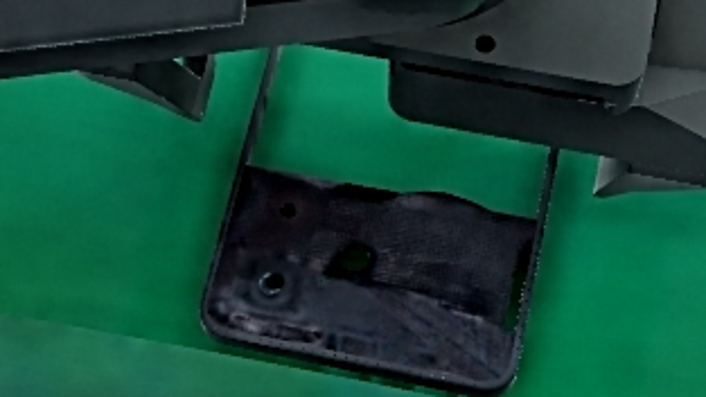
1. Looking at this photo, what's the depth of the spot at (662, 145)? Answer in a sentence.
The distance between the lens and the spot at (662, 145) is 0.383 meters.
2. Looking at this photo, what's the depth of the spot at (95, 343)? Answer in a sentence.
The distance between the lens and the spot at (95, 343) is 0.442 meters.
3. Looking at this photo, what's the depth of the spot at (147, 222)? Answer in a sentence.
The distance between the lens and the spot at (147, 222) is 0.471 meters.
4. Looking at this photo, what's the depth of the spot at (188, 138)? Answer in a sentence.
The distance between the lens and the spot at (188, 138) is 0.482 meters.
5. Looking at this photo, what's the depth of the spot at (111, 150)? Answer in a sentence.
The distance between the lens and the spot at (111, 150) is 0.481 meters.
